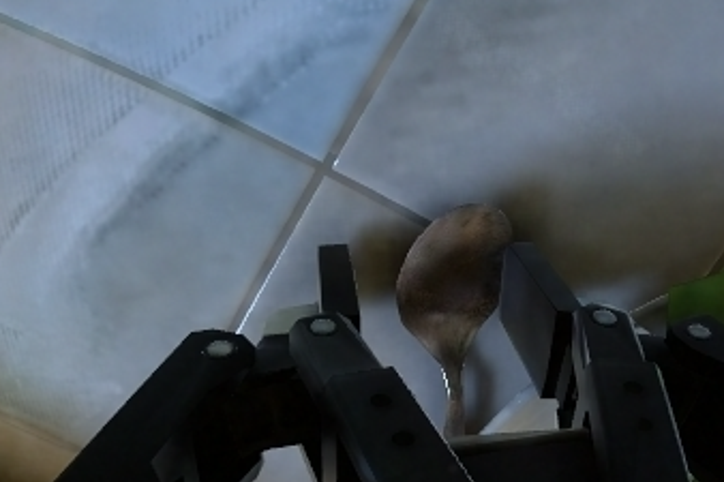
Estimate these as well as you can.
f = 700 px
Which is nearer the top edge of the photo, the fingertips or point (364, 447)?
The fingertips
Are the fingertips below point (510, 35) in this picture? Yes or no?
Yes
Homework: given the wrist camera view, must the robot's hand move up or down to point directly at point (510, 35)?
up
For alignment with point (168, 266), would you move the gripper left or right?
left
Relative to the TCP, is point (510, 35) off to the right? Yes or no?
Yes
